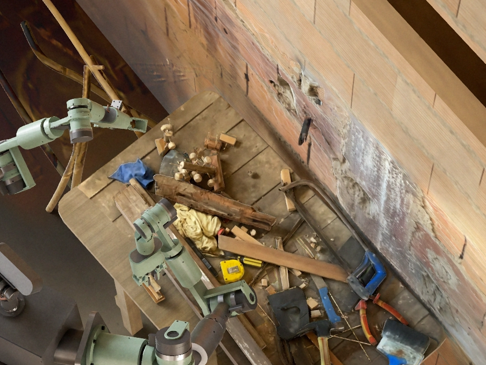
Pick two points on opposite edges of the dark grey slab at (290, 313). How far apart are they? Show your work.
True size: about 9.2 cm
Endpoints: (276, 318), (308, 308)
Size in the image = sqrt((308 - 276)^2 + (318 - 308)^2) = 34 px
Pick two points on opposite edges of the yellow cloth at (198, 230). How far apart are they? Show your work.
True size: about 9.7 cm
Endpoints: (194, 243), (205, 211)
Size in the image = sqrt((205 - 194)^2 + (243 - 211)^2) = 34 px
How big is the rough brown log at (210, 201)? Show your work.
True size: about 35.5 cm
Endpoints: (155, 182), (273, 224)
Size in the image = sqrt((273 - 155)^2 + (224 - 182)^2) = 125 px
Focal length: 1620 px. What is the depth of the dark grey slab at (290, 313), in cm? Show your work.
Distance from the camera = focal length * true size / size in the image = 1620 * 9.2 / 34 = 438.4 cm
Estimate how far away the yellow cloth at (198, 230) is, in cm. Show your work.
Distance from the camera = focal length * true size / size in the image = 1620 * 9.7 / 34 = 462.2 cm
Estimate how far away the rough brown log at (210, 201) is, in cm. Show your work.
Distance from the camera = focal length * true size / size in the image = 1620 * 35.5 / 125 = 460.1 cm
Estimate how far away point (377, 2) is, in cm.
288.1
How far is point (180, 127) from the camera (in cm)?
471.6
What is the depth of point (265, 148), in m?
4.68
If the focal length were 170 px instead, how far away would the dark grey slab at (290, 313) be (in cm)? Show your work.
Distance from the camera = focal length * true size / size in the image = 170 * 9.2 / 34 = 46.0 cm
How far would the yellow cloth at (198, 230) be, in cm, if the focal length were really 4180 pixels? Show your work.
Distance from the camera = focal length * true size / size in the image = 4180 * 9.7 / 34 = 1192.5 cm
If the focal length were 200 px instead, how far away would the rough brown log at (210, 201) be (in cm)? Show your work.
Distance from the camera = focal length * true size / size in the image = 200 * 35.5 / 125 = 56.8 cm
